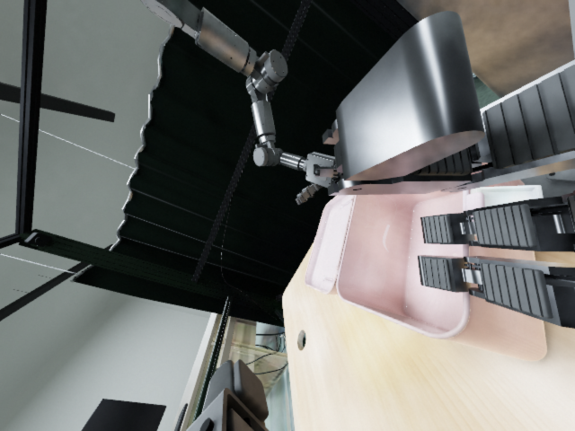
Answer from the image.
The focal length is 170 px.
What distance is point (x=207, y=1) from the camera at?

105.4cm

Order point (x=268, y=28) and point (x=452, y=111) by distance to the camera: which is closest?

point (x=452, y=111)

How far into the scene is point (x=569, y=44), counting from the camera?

14.8cm

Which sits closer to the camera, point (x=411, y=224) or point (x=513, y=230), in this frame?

point (x=513, y=230)

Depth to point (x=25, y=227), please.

104.5cm

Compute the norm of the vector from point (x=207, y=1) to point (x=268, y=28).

38.6cm

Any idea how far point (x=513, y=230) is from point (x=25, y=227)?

195.2cm

